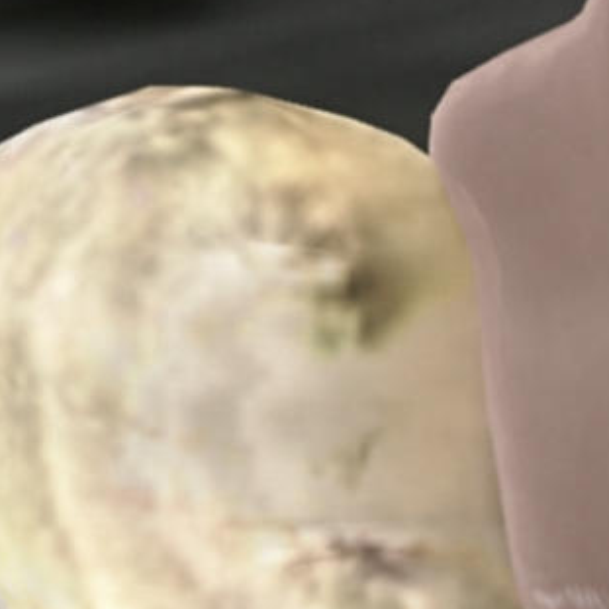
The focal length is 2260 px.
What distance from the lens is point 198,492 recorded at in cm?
21.9

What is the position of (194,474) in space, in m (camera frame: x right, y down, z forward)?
(-0.011, 0.017, 0.219)

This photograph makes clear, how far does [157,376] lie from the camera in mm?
216

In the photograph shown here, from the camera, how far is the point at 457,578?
0.230m

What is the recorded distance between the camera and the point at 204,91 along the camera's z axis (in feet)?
0.737

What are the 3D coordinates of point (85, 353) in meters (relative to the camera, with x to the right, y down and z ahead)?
(-0.021, 0.005, 0.216)

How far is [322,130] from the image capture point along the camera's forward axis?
0.221 meters

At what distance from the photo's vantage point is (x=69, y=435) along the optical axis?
0.722 ft

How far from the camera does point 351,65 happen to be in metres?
0.378

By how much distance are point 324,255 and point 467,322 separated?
0.021 meters

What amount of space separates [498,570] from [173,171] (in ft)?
0.184

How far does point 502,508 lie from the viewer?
24.3cm

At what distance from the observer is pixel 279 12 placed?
38.8 centimetres

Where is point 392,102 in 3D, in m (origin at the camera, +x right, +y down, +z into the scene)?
(0.014, -0.033, 0.371)
